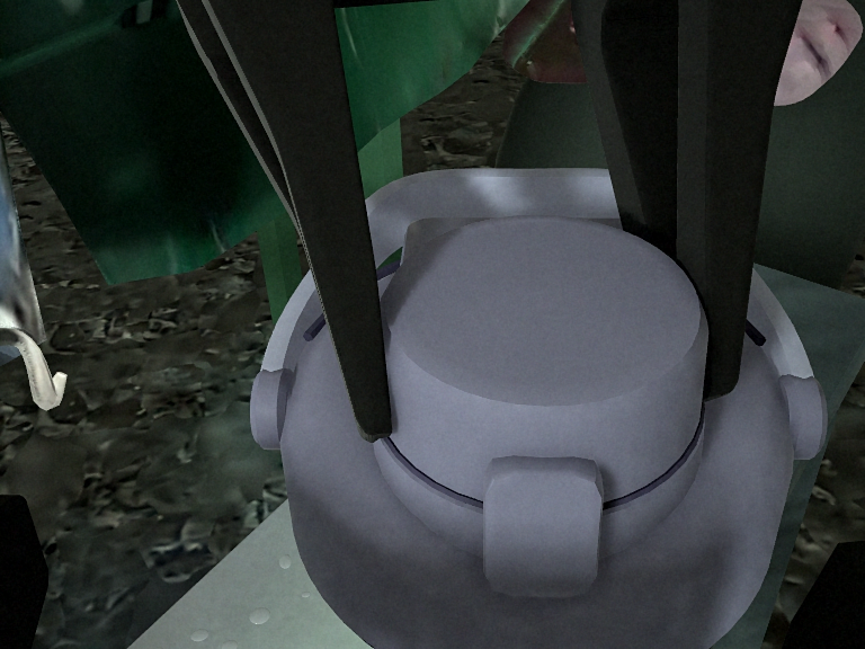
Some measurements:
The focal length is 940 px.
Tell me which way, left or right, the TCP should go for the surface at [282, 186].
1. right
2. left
2

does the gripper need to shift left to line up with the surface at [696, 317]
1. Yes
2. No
2

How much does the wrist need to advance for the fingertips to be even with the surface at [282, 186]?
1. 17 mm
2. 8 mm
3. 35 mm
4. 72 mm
3

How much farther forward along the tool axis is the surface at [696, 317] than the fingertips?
7 mm.

